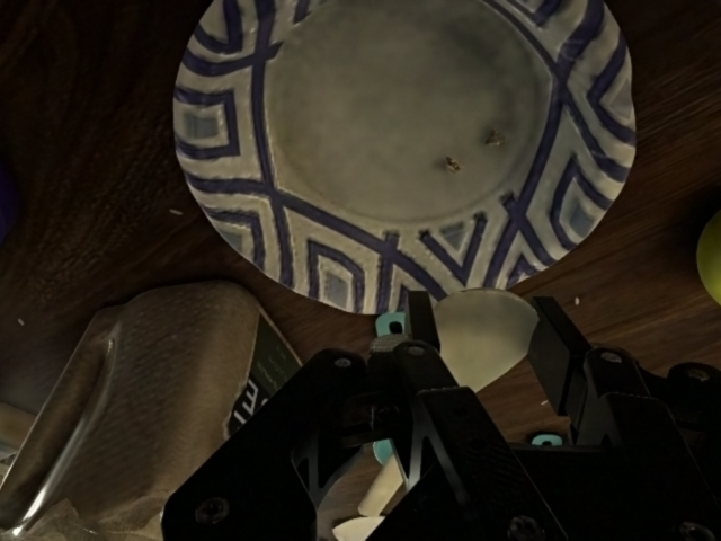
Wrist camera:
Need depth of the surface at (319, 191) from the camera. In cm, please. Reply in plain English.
It's 21.8cm away.
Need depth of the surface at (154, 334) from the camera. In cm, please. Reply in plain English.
It's 24.6cm away.
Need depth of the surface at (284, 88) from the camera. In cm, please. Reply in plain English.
It's 18.6cm away.
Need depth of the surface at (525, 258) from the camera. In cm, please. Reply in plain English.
It's 19.7cm away.
